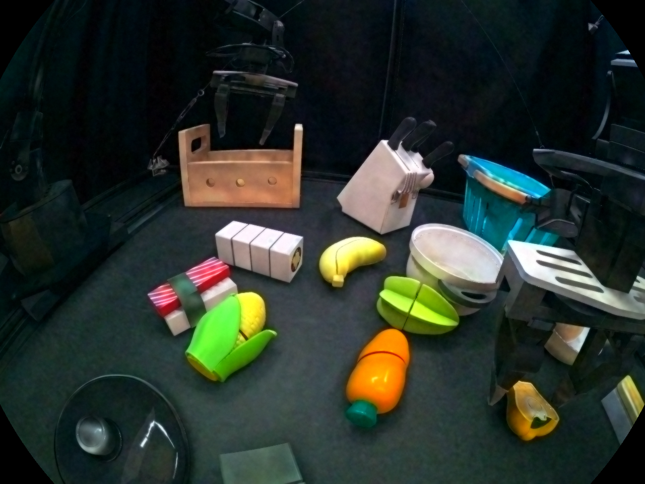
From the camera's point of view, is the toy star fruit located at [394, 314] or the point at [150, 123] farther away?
the point at [150, 123]
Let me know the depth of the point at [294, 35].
about 40.9 cm
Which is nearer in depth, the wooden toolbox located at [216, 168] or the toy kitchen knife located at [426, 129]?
the toy kitchen knife
